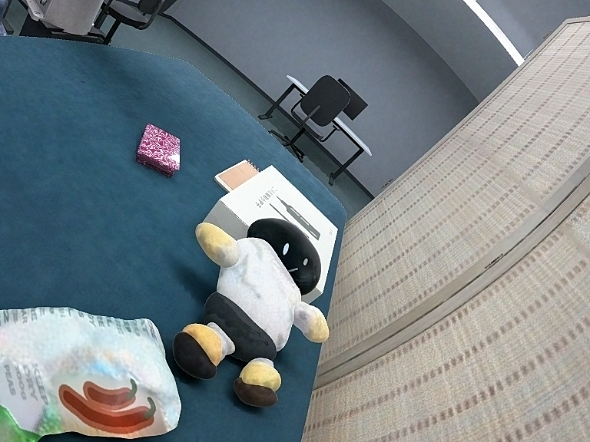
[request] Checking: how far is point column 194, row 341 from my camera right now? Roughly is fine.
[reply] 21cm.
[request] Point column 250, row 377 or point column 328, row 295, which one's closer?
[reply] Point column 250, row 377.
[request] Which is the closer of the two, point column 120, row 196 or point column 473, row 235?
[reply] Point column 120, row 196.
